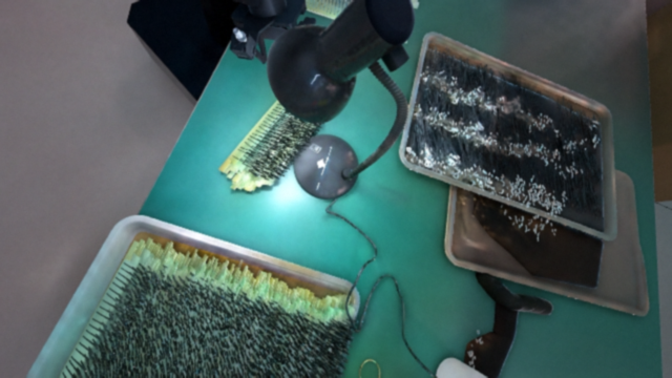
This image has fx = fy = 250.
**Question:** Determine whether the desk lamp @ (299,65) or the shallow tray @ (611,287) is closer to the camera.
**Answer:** Closer: the desk lamp

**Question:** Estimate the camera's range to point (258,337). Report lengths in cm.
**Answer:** That's 39.6 cm.

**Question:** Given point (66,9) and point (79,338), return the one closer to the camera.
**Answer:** The nearer one is point (79,338).

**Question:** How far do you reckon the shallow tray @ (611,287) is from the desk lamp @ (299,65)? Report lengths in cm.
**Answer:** It comes to 90.5 cm.

